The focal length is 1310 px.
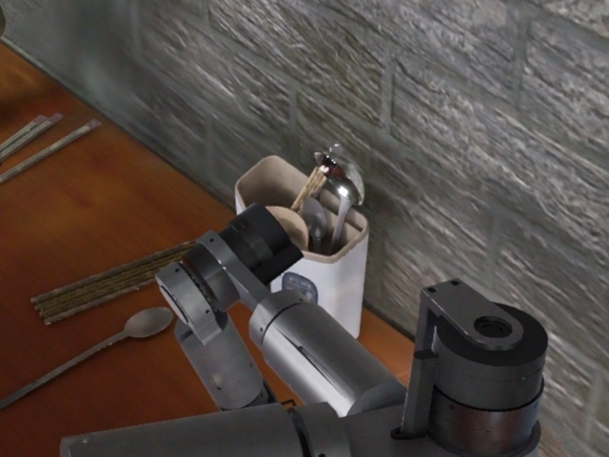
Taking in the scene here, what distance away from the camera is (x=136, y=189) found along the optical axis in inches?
66.39

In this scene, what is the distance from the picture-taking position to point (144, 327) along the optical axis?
1.47 meters

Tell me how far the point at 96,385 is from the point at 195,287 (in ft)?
1.72

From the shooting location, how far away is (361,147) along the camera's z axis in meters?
1.42

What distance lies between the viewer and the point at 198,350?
0.95 meters

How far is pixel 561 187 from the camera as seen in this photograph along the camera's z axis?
1.21 meters

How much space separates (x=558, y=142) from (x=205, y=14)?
1.764 feet

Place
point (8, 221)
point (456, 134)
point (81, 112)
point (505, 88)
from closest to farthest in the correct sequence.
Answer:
point (505, 88) → point (456, 134) → point (8, 221) → point (81, 112)

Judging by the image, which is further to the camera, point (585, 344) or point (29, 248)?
point (29, 248)

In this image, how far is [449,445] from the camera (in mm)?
694

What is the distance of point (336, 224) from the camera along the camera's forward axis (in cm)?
139.8

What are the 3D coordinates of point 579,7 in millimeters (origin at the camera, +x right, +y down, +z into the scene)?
(231, -186, 1104)

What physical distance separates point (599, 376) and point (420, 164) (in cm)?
28.0

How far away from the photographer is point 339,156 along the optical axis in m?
1.33

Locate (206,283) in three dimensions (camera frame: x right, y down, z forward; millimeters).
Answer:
(-68, 38, 919)

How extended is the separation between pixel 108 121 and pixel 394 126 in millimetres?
583

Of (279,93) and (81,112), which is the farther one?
(81,112)

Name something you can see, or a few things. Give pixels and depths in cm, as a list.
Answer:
- chopstick (144,271): 154.9 cm
- silver perforated steel ladle (343,173): 138.1 cm
- wrapped chopsticks (63,142): 176.3 cm
- silver metal spoon (311,219): 142.7 cm
- long steel spoon (143,324): 147.5 cm
